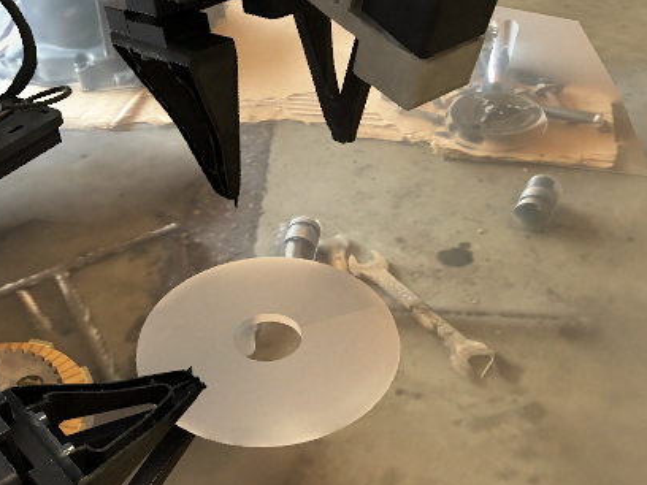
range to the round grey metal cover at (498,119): 28.5 inches
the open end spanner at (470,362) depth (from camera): 20.1 inches
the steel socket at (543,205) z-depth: 24.2 inches
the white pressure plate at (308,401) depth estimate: 14.0 inches
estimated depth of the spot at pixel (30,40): 28.8 inches
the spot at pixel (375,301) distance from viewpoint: 16.0 inches
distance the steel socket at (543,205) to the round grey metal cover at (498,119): 5.3 inches
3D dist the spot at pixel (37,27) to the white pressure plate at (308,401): 24.5 inches
